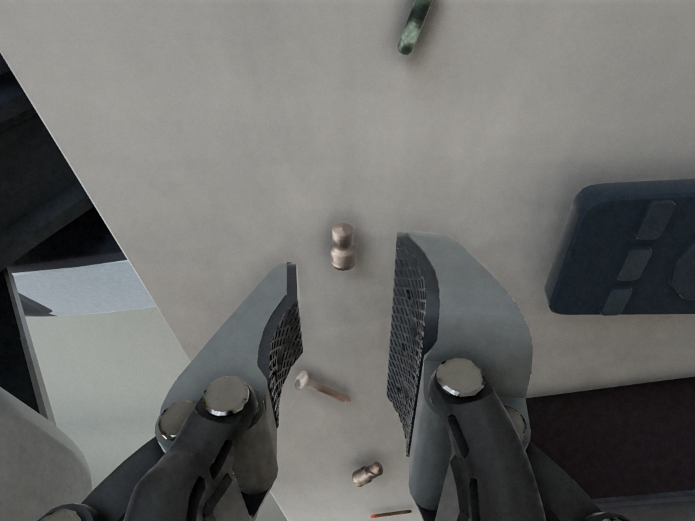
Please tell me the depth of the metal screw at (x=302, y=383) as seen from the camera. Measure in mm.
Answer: Maybe 187mm.
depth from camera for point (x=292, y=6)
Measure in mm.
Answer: The depth is 102mm.
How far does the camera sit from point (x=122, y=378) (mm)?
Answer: 1549mm, roughly.
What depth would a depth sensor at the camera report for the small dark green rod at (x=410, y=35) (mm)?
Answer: Roughly 102mm.
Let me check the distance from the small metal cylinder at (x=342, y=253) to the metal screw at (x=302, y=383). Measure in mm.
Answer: Close to 73mm.
